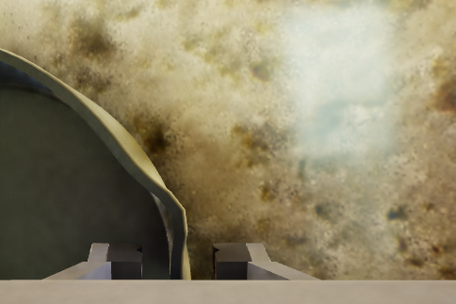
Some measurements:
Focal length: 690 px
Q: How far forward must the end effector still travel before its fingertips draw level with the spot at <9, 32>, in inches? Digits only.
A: 1.7
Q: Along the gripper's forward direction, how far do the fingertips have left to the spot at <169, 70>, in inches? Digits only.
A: 0.5
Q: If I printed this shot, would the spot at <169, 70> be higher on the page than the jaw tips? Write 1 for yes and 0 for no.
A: 1
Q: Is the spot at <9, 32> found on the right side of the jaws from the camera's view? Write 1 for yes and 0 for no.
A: 0
